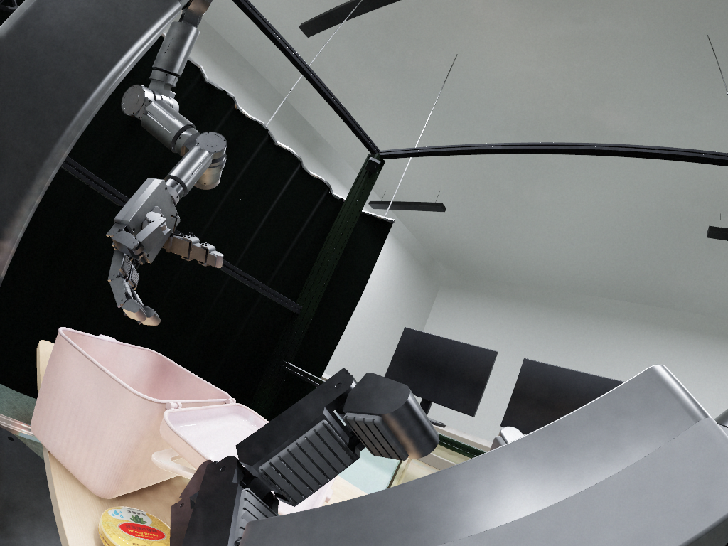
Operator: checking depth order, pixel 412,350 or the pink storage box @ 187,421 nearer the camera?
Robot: The pink storage box @ 187,421.
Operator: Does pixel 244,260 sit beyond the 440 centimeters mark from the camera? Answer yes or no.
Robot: No.
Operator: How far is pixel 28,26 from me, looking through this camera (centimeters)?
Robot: 18.6 centimeters.
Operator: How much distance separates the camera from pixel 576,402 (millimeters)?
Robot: 1484 millimeters.
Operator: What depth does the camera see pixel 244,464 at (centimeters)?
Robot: 11.3 centimeters.
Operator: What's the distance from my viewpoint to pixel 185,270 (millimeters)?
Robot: 1696 millimeters.
